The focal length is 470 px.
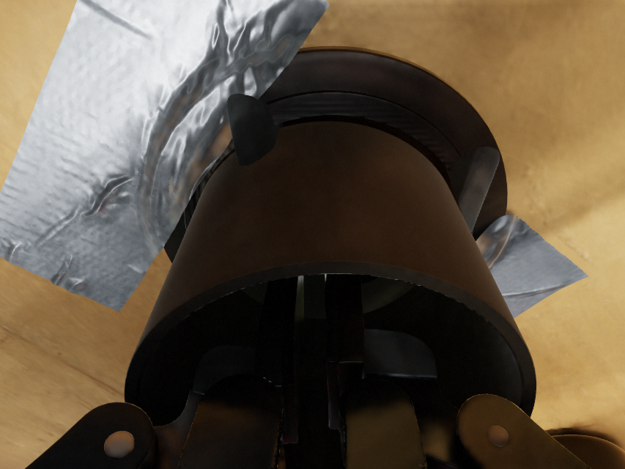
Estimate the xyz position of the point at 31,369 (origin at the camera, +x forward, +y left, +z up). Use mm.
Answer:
(194, 114, -55)

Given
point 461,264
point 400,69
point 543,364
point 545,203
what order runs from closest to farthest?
point 461,264 → point 400,69 → point 545,203 → point 543,364

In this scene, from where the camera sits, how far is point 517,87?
0.121 metres

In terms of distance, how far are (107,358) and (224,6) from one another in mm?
143

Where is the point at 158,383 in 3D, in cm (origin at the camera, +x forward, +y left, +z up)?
(10.2, 3.3, -3.2)

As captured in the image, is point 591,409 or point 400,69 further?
point 591,409

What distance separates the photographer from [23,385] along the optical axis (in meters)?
0.201

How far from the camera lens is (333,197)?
87mm

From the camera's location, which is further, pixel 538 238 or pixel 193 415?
pixel 538 238

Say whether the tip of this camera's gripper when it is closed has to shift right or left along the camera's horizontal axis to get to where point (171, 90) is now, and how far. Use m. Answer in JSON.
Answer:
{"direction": "left", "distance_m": 0.037}

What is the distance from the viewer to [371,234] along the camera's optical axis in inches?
3.05

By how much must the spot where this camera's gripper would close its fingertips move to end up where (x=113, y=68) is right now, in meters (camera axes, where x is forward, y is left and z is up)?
(0.001, 0.051, 0.053)

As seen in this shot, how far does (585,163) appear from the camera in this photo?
134mm

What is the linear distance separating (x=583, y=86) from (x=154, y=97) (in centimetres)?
11.0

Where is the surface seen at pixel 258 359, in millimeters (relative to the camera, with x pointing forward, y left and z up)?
(86, 10, -23)

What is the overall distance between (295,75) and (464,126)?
0.151 feet

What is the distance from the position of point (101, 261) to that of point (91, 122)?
0.050 m

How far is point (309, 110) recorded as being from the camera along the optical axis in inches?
4.65

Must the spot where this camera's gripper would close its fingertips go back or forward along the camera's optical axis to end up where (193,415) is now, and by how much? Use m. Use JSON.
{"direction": "back", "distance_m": 0.038}

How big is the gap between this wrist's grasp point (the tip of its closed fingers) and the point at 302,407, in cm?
4.3

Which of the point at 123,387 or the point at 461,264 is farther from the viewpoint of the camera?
the point at 123,387

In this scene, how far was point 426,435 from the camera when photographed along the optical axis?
0.076 metres

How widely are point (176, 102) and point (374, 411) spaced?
91mm

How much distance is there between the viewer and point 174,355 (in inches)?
4.42

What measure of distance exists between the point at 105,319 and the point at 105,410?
109 mm

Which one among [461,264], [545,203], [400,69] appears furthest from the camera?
[545,203]

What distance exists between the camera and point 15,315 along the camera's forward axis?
0.175 m
